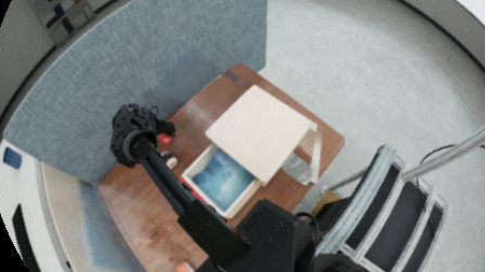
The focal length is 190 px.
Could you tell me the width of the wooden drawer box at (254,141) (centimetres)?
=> Roughly 15.6 centimetres.
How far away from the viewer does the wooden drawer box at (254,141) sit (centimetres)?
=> Roughly 35.3 centimetres.
